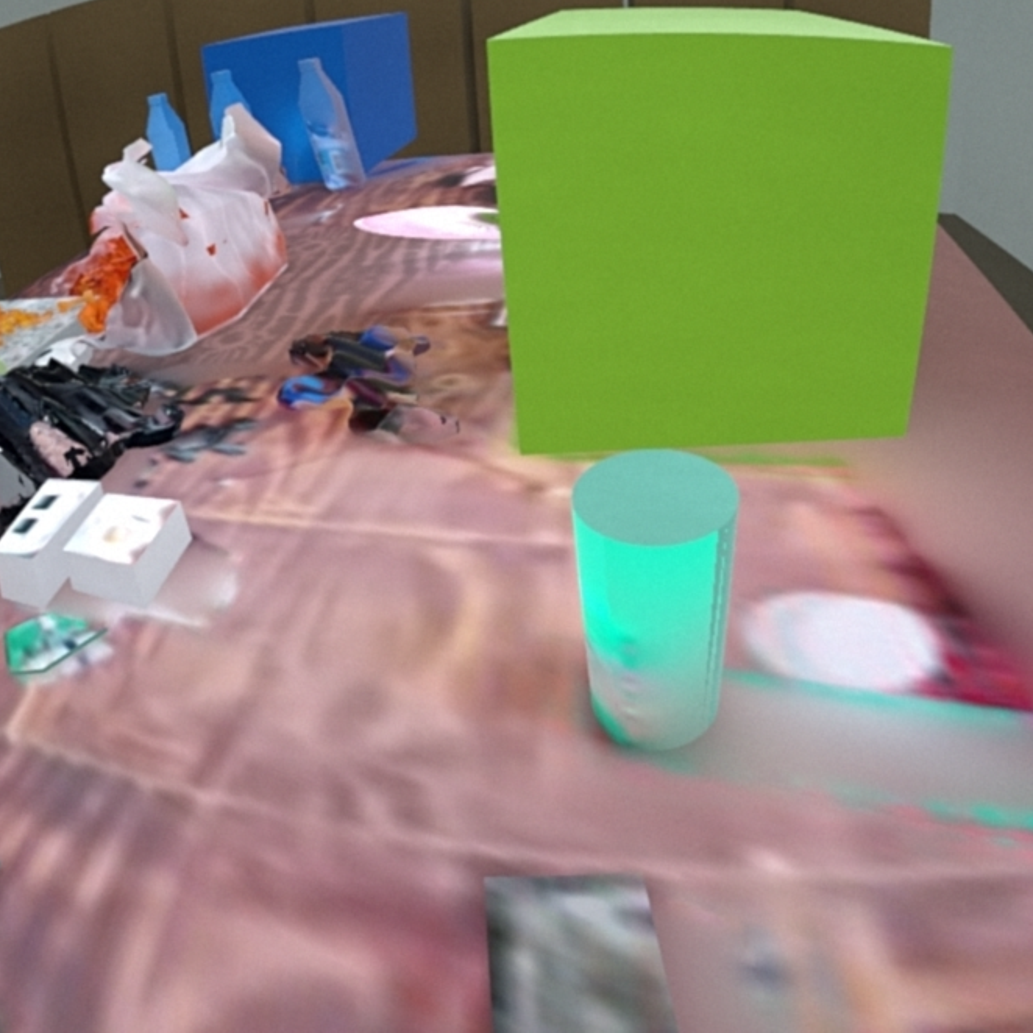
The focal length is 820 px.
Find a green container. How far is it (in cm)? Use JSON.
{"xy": [637, 575], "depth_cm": 26.7}
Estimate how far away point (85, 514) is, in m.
0.419
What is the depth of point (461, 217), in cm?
77.7
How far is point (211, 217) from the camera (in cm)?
70.6
